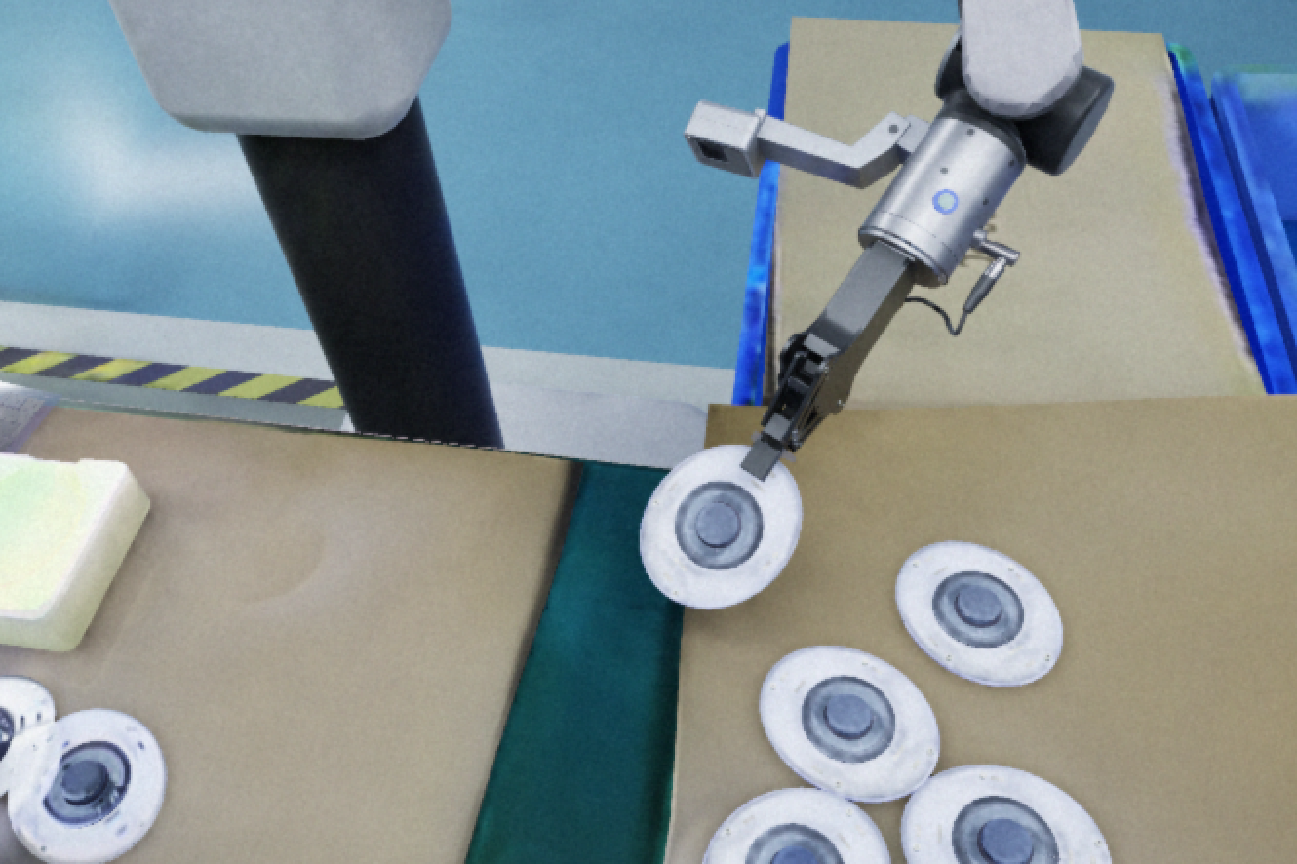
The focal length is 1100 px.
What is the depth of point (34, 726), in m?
0.657
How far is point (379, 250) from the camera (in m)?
0.792
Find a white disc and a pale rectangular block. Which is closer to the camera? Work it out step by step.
White disc: pixel (724, 529), depth ~ 61.1 cm
Pale rectangular block: pixel (2, 529), depth ~ 73.6 cm
Compare the depths: 61.1 < 73.6
Closer: white disc
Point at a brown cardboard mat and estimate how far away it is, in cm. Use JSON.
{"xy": [289, 601], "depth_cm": 69.9}
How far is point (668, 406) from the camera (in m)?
1.355
